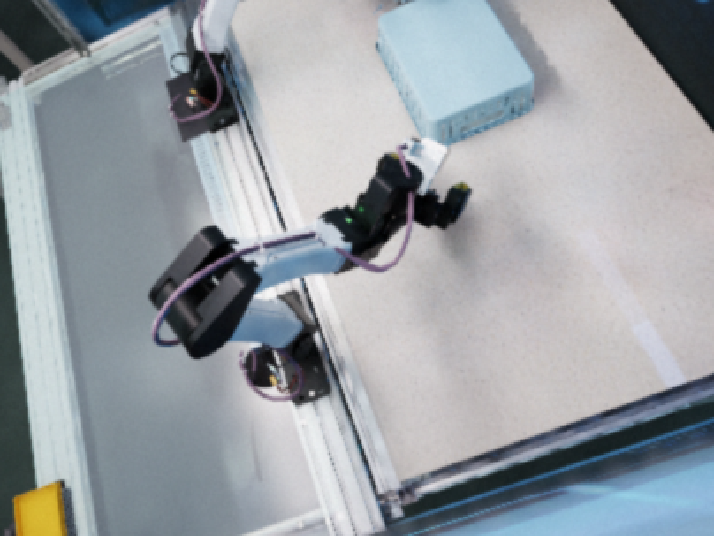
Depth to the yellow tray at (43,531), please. 86.0 cm
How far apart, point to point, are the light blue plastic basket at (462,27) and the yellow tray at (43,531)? 117.0 cm
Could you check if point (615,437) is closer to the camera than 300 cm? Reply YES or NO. YES
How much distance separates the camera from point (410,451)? 88.1 cm
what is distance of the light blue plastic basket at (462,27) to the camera 104.2 cm
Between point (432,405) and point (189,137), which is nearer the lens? point (432,405)
